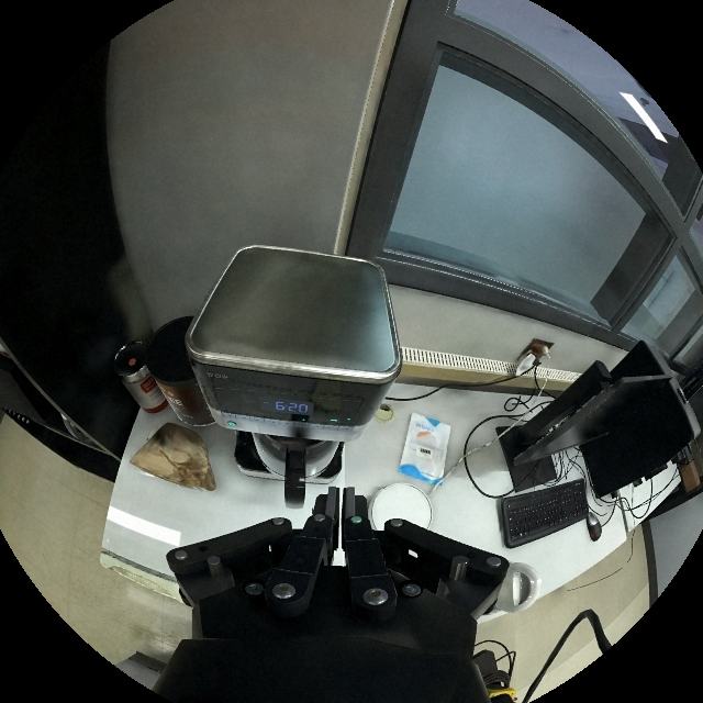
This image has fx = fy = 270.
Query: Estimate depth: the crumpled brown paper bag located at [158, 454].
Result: 38cm
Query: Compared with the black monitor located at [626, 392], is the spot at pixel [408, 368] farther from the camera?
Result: yes
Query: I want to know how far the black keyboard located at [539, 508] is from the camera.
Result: 60cm
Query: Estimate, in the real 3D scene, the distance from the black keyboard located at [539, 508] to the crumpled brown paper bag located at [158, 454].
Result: 101cm
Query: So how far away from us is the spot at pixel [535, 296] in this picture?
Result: 61cm
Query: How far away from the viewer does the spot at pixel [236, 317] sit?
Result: 24cm
